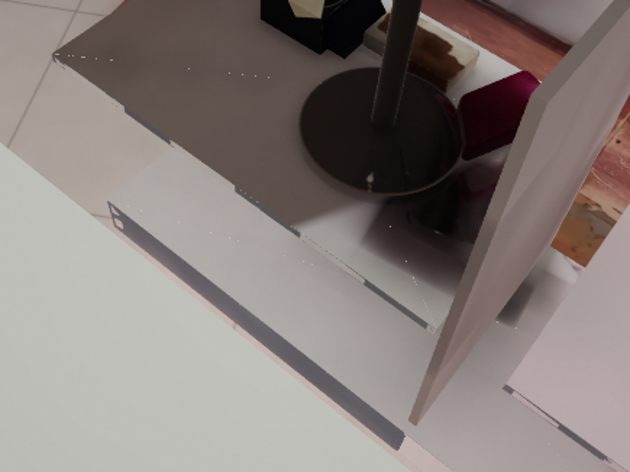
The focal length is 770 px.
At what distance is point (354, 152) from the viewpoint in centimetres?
110.0

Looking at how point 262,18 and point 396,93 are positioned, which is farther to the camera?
point 262,18

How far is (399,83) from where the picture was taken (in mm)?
1039

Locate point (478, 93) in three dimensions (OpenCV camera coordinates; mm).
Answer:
(248, -216, 1157)

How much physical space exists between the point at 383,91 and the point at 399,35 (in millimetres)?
109

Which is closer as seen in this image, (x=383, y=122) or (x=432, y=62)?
(x=383, y=122)

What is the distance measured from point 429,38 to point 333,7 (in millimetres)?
163

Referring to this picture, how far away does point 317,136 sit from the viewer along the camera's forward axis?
1115mm

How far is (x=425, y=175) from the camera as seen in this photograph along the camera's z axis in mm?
1090

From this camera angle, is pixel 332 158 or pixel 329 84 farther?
pixel 329 84

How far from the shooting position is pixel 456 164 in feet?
3.656

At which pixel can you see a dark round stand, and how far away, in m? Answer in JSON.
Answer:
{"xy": [399, 152], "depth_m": 1.104}

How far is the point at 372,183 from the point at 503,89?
26.9cm

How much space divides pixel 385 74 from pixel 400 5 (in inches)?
4.81

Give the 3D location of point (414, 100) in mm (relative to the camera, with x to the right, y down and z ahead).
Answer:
(152, -206, 1160)

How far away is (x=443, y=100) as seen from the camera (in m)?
1.168

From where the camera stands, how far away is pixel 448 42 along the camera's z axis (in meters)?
1.216

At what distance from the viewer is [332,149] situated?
110.3 centimetres
